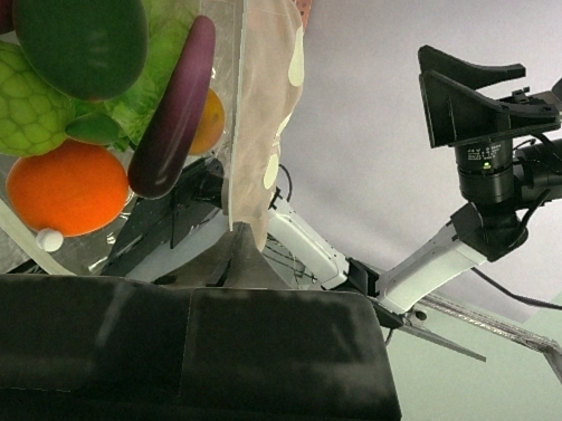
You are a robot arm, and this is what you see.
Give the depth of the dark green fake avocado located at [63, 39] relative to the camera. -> I'd estimate 4.7 inches.
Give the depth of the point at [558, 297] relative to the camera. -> I'd estimate 35.6 inches.
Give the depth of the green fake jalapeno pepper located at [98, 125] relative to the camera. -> I'd estimate 6.8 inches.
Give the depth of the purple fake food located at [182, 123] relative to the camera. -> I'd estimate 8.6 inches.
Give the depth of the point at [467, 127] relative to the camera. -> I'd estimate 12.6 inches.
